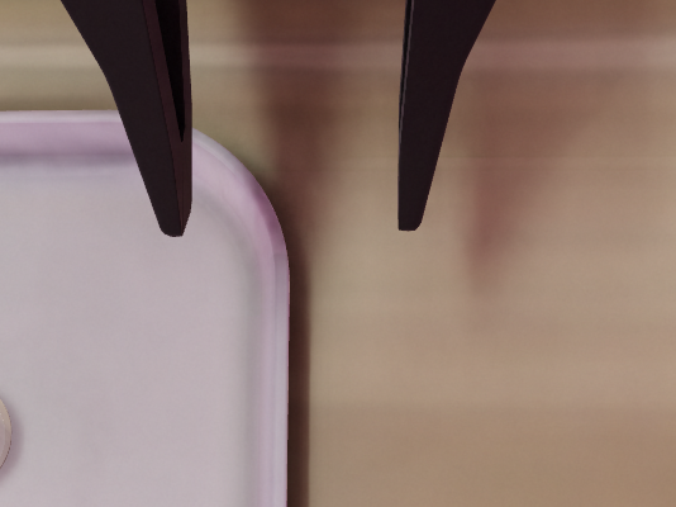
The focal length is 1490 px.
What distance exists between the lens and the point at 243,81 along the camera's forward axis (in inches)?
12.86

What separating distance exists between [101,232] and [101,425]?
0.136 feet

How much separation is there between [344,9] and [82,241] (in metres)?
0.077

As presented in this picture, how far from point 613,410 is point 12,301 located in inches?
4.94

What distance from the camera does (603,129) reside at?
1.056ft

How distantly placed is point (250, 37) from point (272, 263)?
0.192ft

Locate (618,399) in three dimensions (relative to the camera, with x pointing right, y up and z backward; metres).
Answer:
(0.056, -0.029, -0.304)

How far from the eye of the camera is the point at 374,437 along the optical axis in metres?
0.302

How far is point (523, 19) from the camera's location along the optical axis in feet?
1.083

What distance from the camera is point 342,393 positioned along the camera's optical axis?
30.5cm

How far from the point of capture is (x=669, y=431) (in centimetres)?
30.2

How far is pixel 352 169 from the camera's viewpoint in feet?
1.050

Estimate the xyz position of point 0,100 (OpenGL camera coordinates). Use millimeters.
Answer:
(-74, 34, -326)

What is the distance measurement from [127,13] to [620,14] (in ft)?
0.484

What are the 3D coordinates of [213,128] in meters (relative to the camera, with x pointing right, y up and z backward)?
(-0.027, 0.027, -0.323)

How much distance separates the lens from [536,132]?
0.322 meters

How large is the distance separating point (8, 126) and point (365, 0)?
0.273ft

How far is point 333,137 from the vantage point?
322 millimetres
